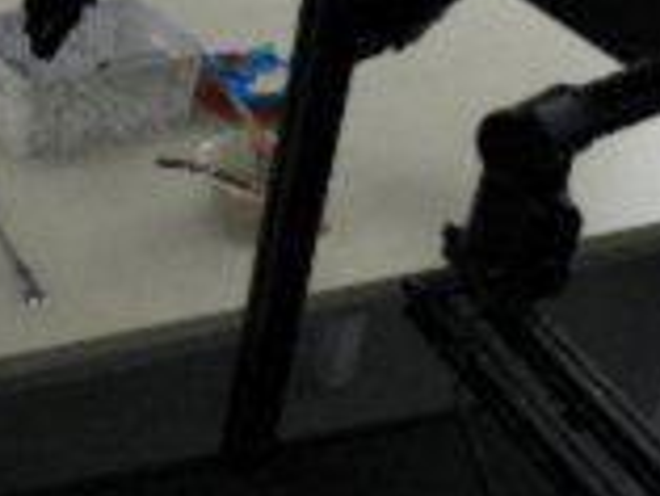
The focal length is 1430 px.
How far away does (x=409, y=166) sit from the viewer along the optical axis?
148.7cm

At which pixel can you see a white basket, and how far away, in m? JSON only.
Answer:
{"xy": [48, 128], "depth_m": 1.348}

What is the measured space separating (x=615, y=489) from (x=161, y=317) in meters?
0.39

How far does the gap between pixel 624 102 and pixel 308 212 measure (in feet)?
0.98

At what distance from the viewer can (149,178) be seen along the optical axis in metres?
1.37

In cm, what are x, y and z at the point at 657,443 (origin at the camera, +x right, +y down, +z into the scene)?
(26.0, 15.6, 117.3)

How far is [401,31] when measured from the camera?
1250 millimetres

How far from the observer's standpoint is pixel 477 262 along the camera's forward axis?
125.9cm

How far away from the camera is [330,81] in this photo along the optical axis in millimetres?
924

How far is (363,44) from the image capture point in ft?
4.13

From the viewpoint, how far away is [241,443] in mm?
1070

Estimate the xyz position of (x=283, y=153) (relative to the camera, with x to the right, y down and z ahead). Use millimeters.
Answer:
(-32, -63, 958)

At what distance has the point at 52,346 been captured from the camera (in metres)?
1.13

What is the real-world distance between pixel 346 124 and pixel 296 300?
1.826 feet
